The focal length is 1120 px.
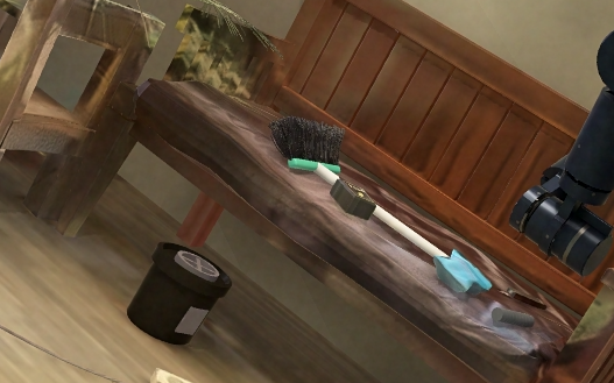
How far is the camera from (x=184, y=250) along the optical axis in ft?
7.876

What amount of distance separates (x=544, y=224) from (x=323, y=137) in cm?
87.0

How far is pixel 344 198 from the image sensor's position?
224.4 cm

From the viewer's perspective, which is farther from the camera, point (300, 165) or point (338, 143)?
point (338, 143)

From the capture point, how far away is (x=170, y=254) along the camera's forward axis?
2.350m

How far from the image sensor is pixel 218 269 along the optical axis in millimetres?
2394

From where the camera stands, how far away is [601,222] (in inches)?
63.44

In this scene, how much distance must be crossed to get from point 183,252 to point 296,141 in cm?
33.2

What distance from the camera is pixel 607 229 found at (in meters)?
1.607

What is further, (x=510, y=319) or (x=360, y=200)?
(x=360, y=200)

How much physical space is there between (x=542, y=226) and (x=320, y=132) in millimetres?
862

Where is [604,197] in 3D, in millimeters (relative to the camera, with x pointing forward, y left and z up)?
(1597, -421, -8)

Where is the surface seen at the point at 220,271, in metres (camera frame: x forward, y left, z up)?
(2.389, 0.183, -0.171)

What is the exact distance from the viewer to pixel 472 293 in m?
2.156

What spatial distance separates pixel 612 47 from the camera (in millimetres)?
1412

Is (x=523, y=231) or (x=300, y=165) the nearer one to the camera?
(x=523, y=231)

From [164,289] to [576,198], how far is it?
985 millimetres
